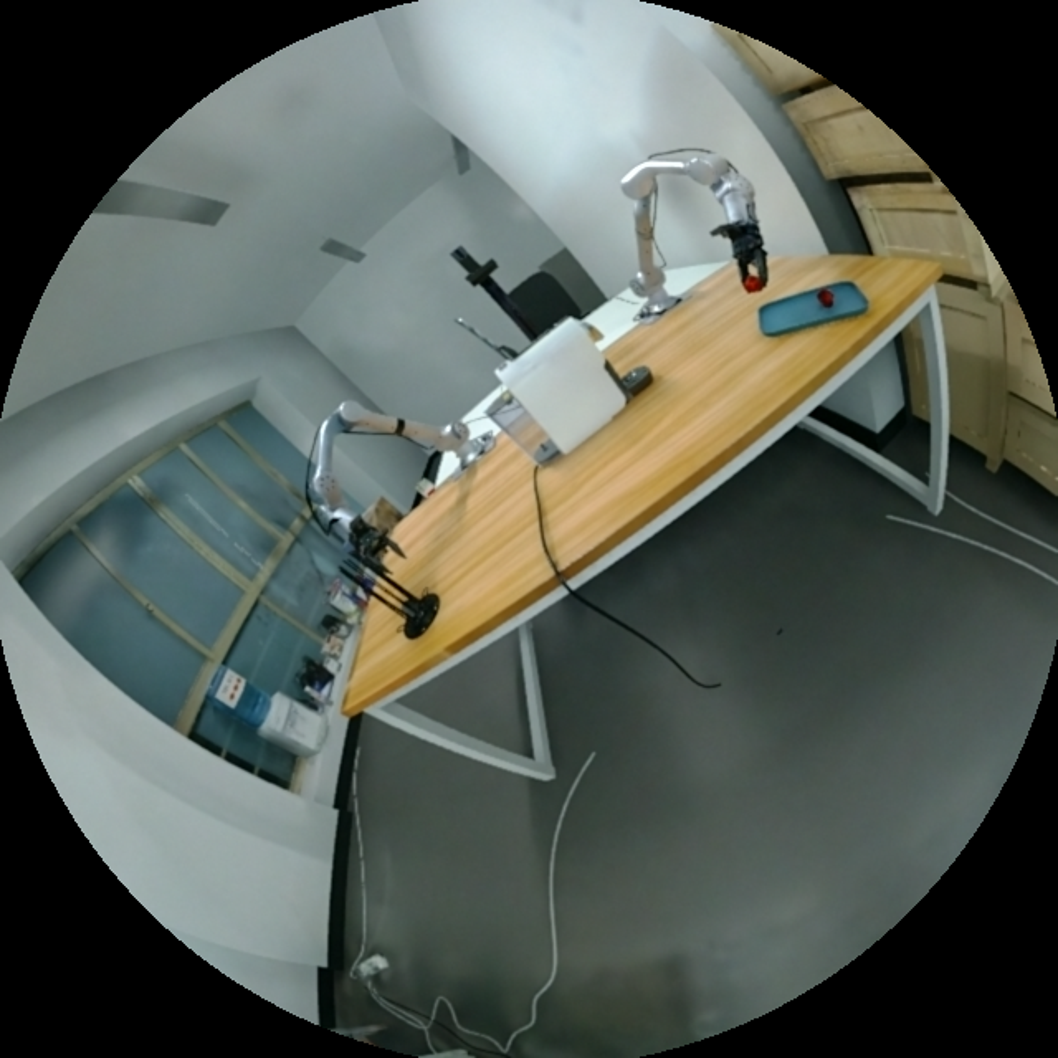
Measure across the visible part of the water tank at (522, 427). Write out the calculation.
Real size ≈ 18.1 cm
Opposite edges: (495, 400), (555, 460)
Size in pixels = √((555 − 495)² + (460 − 400)²) = 85 px
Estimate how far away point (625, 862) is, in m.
0.701
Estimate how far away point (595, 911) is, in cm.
62.0
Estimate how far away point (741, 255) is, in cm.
47.4
